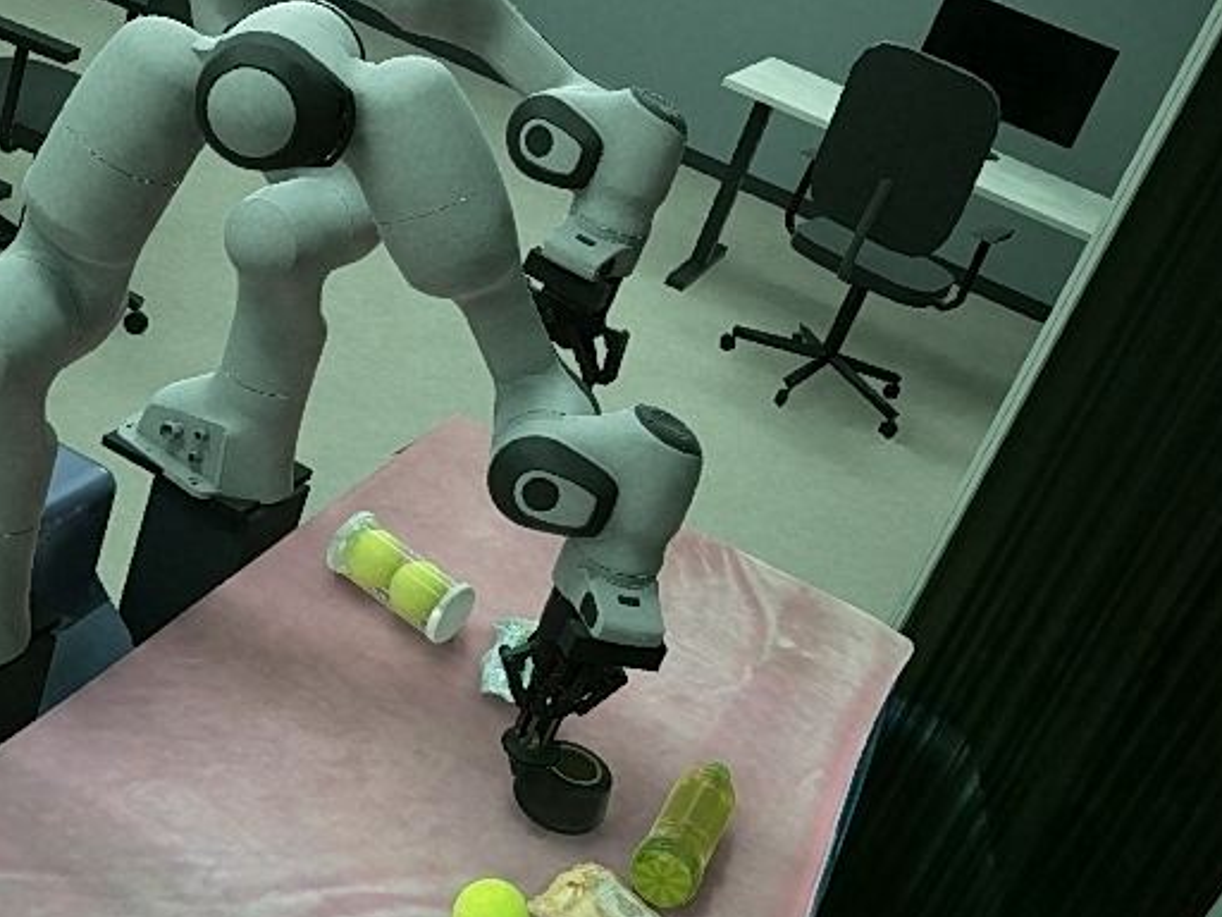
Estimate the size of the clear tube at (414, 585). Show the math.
True span ≈ 16.6 cm
Endpoints: (346, 534), (463, 623)
Span in the image = sqrt((463 - 346)^2 + (623 - 534)^2) = 147 px
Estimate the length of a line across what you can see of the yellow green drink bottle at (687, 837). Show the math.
True span ≈ 6.2 cm
Endpoints: (655, 821), (713, 850)
Span in the image = sqrt((713 - 655)^2 + (850 - 821)^2) = 65 px
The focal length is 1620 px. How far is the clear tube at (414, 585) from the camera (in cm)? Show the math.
Depth = focal length * true span / span in the image = 1620 * 16.6 / 147 = 182.9 cm
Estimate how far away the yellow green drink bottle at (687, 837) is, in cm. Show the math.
Depth = focal length * true span / span in the image = 1620 * 6.2 / 65 = 154.5 cm
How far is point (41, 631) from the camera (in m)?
1.587
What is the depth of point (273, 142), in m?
1.198
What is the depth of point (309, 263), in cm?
176.2
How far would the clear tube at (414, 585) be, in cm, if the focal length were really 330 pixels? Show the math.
Depth = focal length * true span / span in the image = 330 * 16.6 / 147 = 37.3 cm
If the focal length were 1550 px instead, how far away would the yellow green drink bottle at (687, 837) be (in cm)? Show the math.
Depth = focal length * true span / span in the image = 1550 * 6.2 / 65 = 147.8 cm
